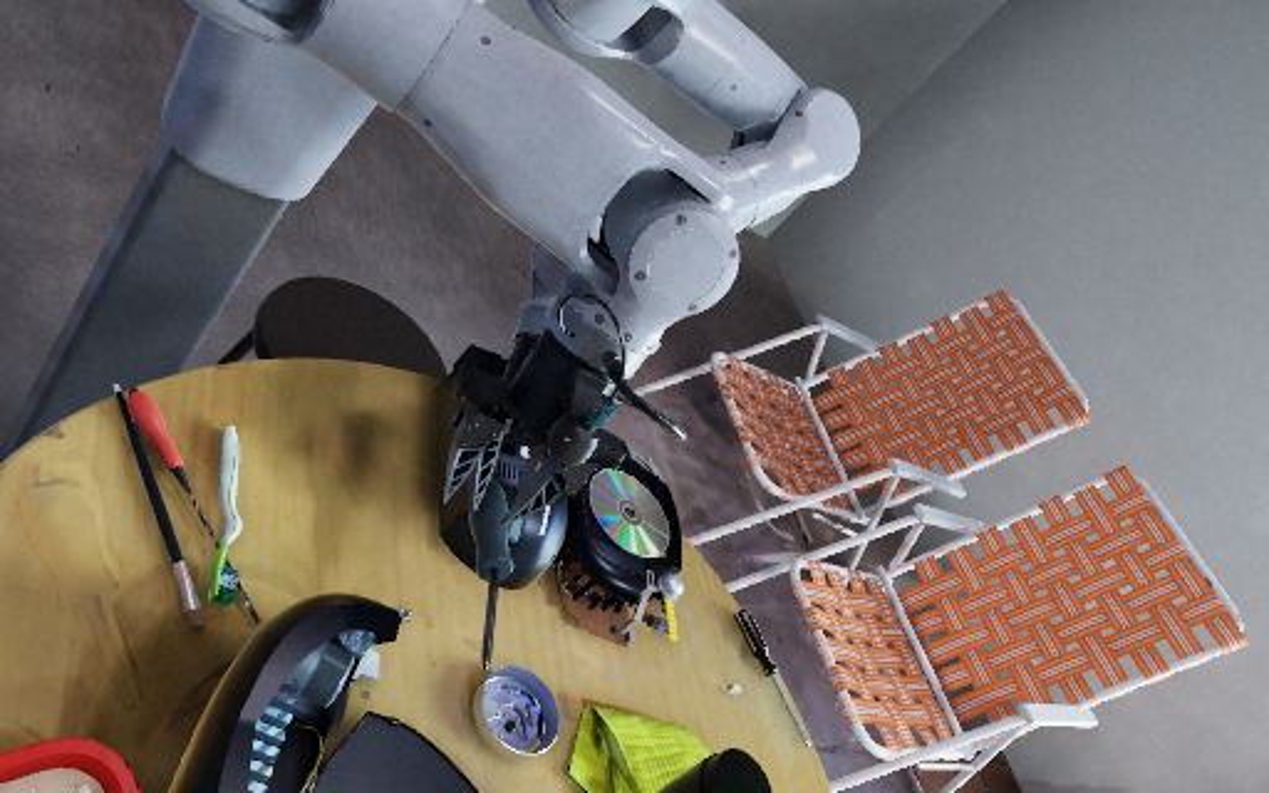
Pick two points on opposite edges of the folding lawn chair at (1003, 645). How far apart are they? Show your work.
True size ≈ 55.0 cm
Endpoints: (938, 508), (1043, 728)
Apparent size = √((1043 − 938)² + (728 − 508)²) = 244 px
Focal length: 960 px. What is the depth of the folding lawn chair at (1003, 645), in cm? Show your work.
Distance = focal length × true size ÷ apparent size = 960 × 55.0 ÷ 244 = 216.4 cm
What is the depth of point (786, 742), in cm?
115.5
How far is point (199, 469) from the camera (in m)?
0.86
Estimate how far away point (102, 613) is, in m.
0.73
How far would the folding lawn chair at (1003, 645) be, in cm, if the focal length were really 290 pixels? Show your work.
Distance = focal length × true size ÷ apparent size = 290 × 55.0 ÷ 244 = 65.4 cm
